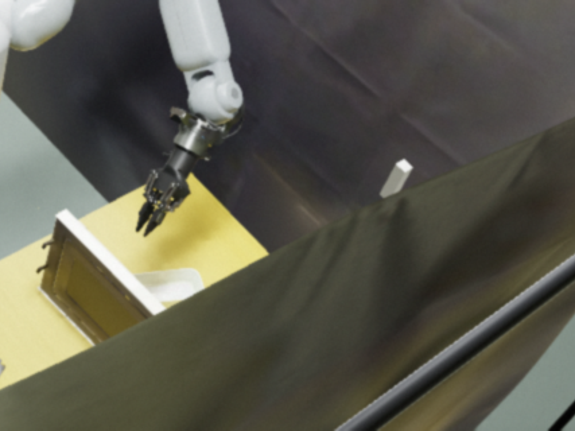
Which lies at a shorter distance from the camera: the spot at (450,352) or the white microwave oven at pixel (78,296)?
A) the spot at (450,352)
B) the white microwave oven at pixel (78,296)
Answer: A)
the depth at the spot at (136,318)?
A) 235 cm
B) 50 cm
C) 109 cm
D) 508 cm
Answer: A)
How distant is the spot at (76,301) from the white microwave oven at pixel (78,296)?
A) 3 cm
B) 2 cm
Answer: B)
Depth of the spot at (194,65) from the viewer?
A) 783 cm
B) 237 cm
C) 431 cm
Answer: B)
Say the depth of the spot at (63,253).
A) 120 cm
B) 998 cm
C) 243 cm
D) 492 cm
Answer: C)
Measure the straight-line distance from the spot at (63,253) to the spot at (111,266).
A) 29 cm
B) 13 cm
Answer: B)
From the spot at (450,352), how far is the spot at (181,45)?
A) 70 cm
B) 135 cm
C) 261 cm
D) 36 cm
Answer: B)
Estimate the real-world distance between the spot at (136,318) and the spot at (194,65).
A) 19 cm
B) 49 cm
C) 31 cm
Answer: B)
